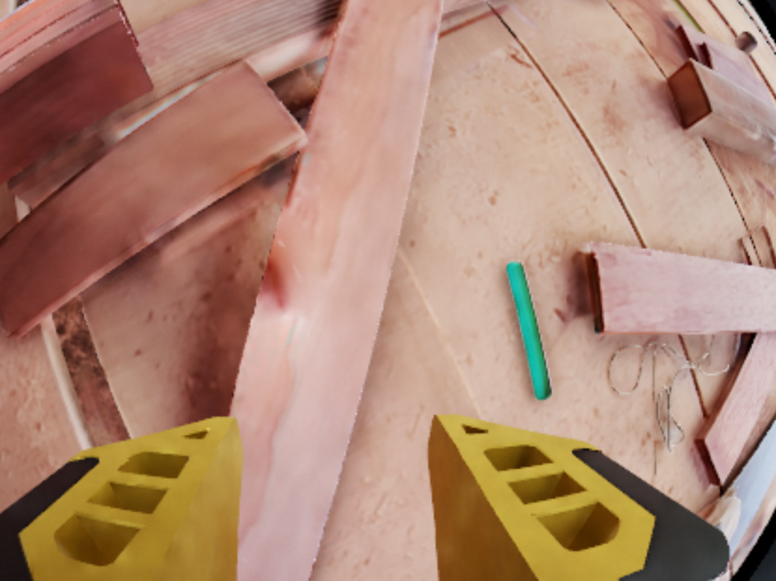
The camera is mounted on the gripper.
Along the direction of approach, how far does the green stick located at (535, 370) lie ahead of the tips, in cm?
12.1
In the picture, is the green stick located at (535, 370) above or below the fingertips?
above
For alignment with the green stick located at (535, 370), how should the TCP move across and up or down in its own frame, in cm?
right 12.6, down 8.4
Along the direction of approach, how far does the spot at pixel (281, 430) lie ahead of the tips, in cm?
8.2
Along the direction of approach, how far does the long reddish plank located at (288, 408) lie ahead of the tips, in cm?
8.9
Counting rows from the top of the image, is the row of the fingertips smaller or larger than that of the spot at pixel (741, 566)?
smaller
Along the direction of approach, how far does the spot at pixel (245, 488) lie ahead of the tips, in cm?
6.3
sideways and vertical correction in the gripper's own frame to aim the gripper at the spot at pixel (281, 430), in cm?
left 2.5, down 8.4
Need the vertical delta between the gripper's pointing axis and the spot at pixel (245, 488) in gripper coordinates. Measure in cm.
down 11.0
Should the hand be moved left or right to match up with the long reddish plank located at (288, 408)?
left
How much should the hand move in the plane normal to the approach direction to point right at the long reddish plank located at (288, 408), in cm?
left 2.1, down 7.4
